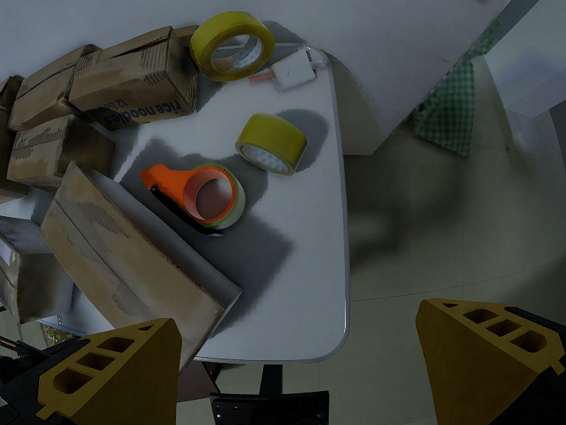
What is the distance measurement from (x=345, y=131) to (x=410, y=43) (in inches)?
19.36

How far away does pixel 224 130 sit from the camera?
40.7cm

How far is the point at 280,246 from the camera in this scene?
38.4 cm

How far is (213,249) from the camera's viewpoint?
38.4 cm

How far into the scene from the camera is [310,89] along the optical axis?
1.362 ft

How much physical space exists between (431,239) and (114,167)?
128.9 centimetres

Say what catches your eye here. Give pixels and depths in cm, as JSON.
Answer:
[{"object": "long brown cardboard box", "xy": [133, 275], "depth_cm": 25.6}, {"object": "yellow tape roll", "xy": [226, 71], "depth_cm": 38.4}]

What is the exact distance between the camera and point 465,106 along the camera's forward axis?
0.96 m

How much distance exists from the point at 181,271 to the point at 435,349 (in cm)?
25.0

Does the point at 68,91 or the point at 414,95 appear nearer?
the point at 68,91

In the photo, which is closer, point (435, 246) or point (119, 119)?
point (119, 119)

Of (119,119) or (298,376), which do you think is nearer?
(119,119)

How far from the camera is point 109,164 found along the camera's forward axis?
395 millimetres

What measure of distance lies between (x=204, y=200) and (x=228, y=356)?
0.26 m

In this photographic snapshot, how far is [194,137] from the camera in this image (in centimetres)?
40.6

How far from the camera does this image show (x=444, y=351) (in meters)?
0.07

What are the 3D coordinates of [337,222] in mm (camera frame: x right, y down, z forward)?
(85, 16, 388)

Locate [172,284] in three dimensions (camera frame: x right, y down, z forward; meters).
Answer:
(-0.122, 0.080, 0.254)
